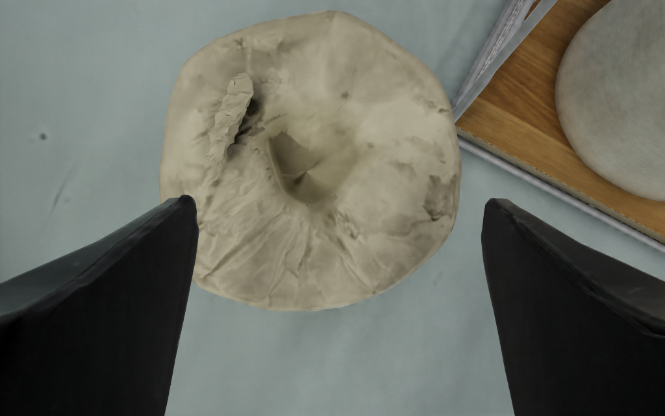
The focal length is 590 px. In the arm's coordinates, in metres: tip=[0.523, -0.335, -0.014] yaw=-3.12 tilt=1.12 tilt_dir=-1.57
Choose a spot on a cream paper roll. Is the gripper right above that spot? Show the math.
Cream paper roll: pixel (307, 166)
Where the gripper would land: (330, 222)
Error right in the image: about -0.008 m
Error up in the image: about 0.025 m
Image right, in the arm's axes = (cos(yaw), sin(yaw)) = (cos(-3.12), sin(-3.12)) = (-1.000, -0.022)
Image up, in the arm's axes = (-sin(yaw), cos(yaw)) = (0.022, -1.000)
Move = error right * image right + error up * image up = -0.008 * (-1.000, -0.022) + 0.025 * (0.022, -1.000) = (0.009, -0.025) m
New position = tip + move = (0.523, -0.335) + (0.009, -0.025) = (0.532, -0.360) m
Distance to move = sqrt(0.009^2 + (-0.025)^2) = 0.027 m
Lined up (within 0.02 m)? 0.027 >= 0.02, so no
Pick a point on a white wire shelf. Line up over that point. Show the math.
White wire shelf: pixel (469, 93)
Where the gripper would land: (330, 222)
Error right in the image: about 0.064 m
Error up in the image: about 0.066 m
Image right, in the arm's axes = (cos(yaw), sin(yaw)) = (cos(-3.12), sin(-3.12)) = (-1.000, -0.022)
Image up, in the arm's axes = (-sin(yaw), cos(yaw)) = (0.022, -1.000)
Move = error right * image right + error up * image up = 0.064 * (-1.000, -0.022) + 0.066 * (0.022, -1.000) = (-0.063, -0.067) m
New position = tip + move = (0.523, -0.335) + (-0.063, -0.067) = (0.460, -0.402) m
Distance to move = sqrt((-0.063)^2 + (-0.067)^2) = 0.092 m
Already lined up (within 0.02 m)? 0.092 >= 0.02, so no
